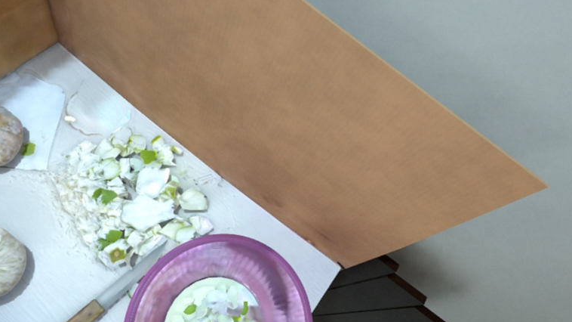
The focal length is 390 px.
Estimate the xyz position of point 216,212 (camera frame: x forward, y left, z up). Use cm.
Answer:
(84.9, 15.2, -11.1)

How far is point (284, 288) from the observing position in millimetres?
747

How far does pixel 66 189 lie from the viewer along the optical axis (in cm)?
76.0

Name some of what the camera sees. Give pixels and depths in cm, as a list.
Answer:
- knife (143,268): 75.2 cm

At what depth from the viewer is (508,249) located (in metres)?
0.745

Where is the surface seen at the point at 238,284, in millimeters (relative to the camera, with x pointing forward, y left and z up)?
(789, 96, -250)

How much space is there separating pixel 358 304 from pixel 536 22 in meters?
0.821

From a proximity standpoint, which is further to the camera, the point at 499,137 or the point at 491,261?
the point at 491,261

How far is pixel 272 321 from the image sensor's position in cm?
77.0

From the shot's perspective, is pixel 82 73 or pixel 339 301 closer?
pixel 82 73

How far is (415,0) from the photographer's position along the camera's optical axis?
49.0 centimetres

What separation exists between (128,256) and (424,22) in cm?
64.2

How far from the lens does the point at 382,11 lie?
1.728 ft

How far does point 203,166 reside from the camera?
88.0 cm

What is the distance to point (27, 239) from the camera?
0.724 meters

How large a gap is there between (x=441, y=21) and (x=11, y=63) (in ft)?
2.757

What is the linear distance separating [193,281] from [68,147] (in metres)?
0.381

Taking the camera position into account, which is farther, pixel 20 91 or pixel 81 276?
pixel 20 91
